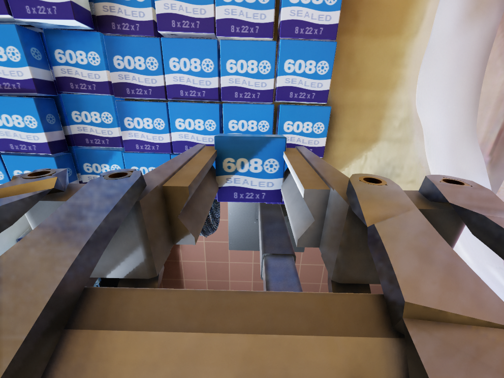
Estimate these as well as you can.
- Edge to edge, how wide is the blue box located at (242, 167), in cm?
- It's about 3.6 centimeters across.
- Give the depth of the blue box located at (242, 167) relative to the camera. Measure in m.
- 0.104 meters.
